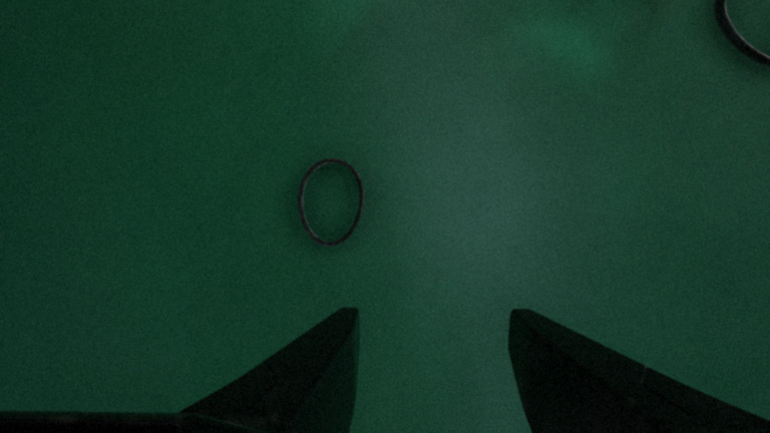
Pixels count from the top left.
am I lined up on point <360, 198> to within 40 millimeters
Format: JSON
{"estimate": true}
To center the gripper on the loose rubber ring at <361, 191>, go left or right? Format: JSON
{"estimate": "left"}
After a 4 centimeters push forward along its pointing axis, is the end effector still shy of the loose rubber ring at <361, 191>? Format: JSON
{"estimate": true}
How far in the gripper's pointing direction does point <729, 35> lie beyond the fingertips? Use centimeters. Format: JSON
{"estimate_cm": 6.7}
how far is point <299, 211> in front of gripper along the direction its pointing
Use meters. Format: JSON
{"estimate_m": 0.054}
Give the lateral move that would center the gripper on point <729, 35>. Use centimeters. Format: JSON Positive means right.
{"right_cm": 10.0}
